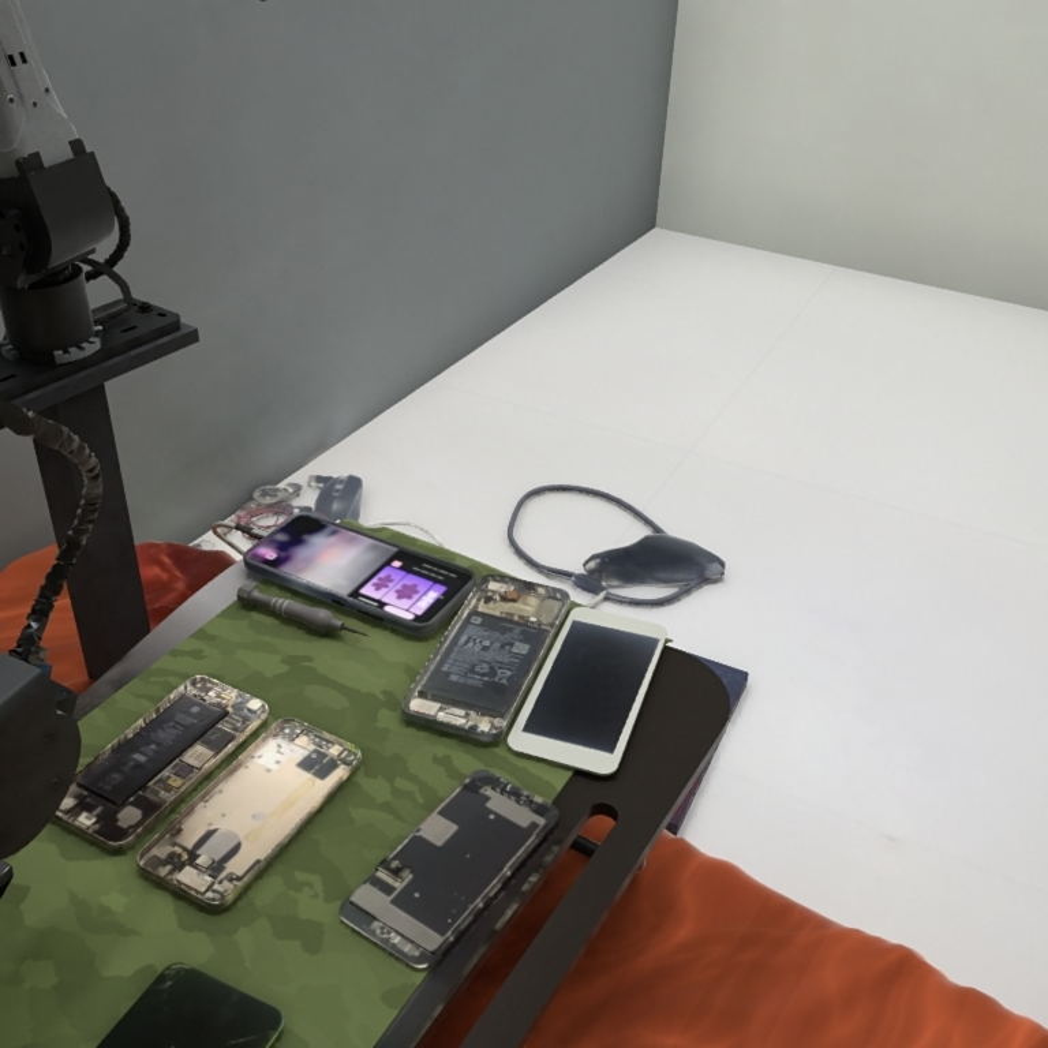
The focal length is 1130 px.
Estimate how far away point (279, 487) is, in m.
1.536
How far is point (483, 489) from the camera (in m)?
1.582
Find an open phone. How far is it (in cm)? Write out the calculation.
Position in the image: (164, 734)
Opposite edges: (79, 832), (233, 687)
Apparent size = √((233 - 79)² + (832 - 687)²) = 212 px
Physical size ≈ 13.7 cm
Depth = focal length · physical size / apparent size = 1130 · 13.7 / 212 = 73.0 cm
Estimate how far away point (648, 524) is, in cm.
151.1
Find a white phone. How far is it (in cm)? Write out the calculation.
Position in the image: (598, 644)
Opposite edges: (541, 671), (639, 707)
Apparent size = √((639 - 541)² + (707 - 671)²) = 104 px
Physical size ≈ 7.4 cm
Depth = focal length · physical size / apparent size = 1130 · 7.4 / 104 = 80.4 cm
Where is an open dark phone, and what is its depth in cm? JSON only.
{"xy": [511, 636], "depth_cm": 80.6}
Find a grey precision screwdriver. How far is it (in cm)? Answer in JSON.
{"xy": [285, 606], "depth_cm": 82.1}
